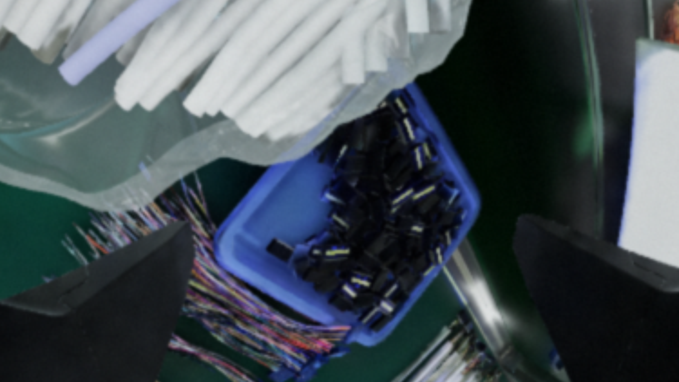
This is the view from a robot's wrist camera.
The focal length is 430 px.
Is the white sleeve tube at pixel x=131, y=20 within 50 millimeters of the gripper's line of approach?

no

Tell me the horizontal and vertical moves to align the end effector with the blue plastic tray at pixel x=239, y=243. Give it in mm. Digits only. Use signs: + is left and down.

66, 100

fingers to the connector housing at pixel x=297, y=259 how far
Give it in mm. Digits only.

224

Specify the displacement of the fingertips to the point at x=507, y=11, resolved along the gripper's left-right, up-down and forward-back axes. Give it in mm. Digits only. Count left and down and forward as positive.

-193, -64, 350

